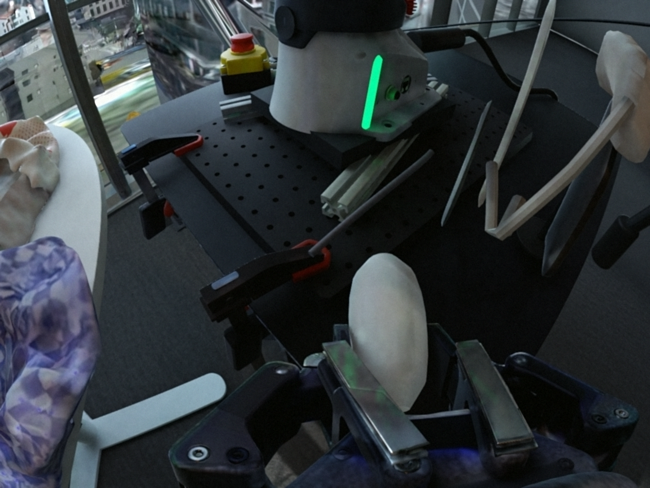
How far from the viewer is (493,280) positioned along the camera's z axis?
0.283 m

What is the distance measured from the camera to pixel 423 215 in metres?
0.316

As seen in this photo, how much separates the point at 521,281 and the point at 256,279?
242 millimetres

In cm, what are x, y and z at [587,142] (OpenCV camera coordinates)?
(14.0, -5.4, 13.5)

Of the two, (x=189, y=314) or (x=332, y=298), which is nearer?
(x=332, y=298)

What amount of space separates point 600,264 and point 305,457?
827mm

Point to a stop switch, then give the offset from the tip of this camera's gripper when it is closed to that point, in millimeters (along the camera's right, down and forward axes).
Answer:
[236, 62], offset (-167, -329, 291)

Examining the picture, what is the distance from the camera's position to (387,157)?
33.4 cm

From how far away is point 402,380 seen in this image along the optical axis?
0.421 ft

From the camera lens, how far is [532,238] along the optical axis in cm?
29.5

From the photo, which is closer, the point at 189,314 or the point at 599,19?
the point at 599,19

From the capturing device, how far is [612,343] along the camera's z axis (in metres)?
0.970

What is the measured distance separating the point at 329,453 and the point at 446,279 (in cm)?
23.7

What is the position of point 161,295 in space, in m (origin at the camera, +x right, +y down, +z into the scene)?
(-0.578, 0.182, 1.080)

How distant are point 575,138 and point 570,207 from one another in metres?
0.445

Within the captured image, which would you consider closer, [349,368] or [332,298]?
[349,368]

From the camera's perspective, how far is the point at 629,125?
0.119 m

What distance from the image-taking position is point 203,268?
1160 millimetres
